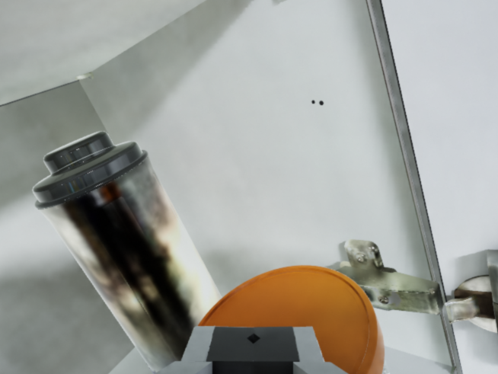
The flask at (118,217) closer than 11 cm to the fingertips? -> no
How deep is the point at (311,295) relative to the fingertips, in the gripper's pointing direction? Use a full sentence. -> Along the gripper's pointing direction, the point at (311,295) lies ahead of the fingertips by 5.1 cm.
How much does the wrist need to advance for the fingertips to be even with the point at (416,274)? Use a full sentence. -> Depth-wise, along the approach, the point at (416,274) lies in front of the fingers by 9.9 cm.
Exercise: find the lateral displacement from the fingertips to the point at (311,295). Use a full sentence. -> Compared with the fingertips, the point at (311,295) sits off to the side by 2.3 cm right.
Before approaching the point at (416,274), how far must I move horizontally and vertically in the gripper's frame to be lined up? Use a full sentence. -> The in-plane displacement from the gripper axis to the point at (416,274) amounts to 8.8 cm right and 1.4 cm down.
